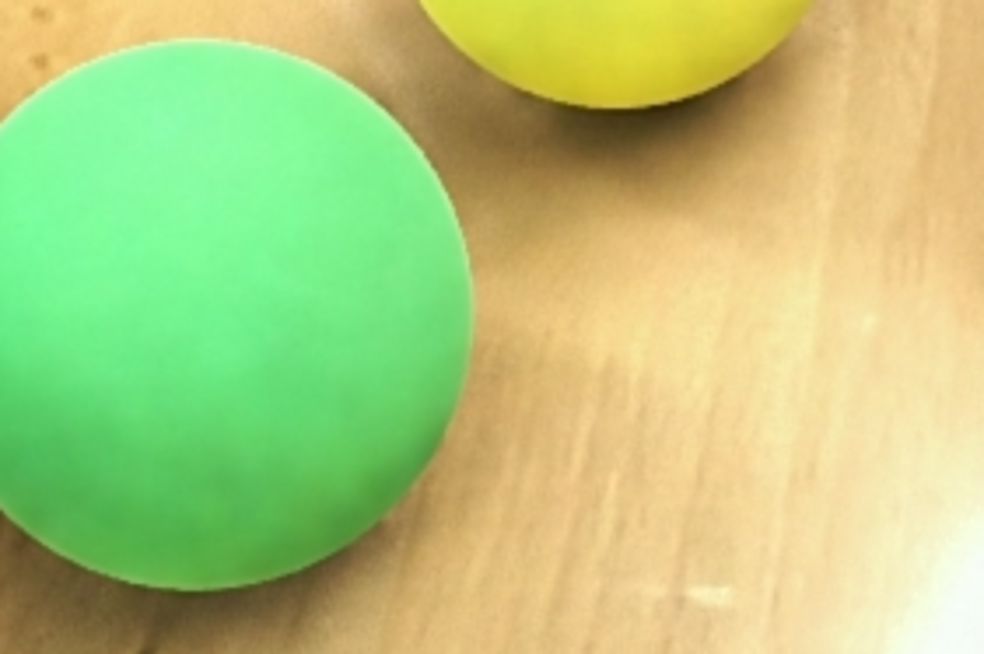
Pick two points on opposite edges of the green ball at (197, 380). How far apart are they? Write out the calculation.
True size ≈ 5.8 cm
Edges: (197, 39), (197, 591)
Size in pixels = 591 - 39 = 552 px
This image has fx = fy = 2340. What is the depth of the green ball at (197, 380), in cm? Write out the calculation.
Depth = focal length × true size / size in pixels = 2340 × 5.8 / 552 = 24.6 cm
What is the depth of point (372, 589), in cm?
26.7
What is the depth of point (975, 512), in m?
0.27
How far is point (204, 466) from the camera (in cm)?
23.2
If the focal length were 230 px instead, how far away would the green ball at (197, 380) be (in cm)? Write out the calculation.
Depth = focal length × true size / size in pixels = 230 × 5.8 / 552 = 2.4 cm
